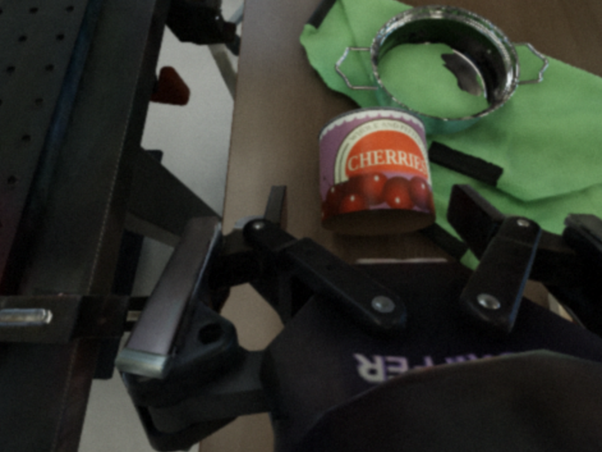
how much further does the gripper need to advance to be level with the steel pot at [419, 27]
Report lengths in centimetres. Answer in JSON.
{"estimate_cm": 11.4}
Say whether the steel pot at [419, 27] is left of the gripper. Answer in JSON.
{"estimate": false}
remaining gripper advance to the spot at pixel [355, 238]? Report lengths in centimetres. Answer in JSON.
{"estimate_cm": 1.6}
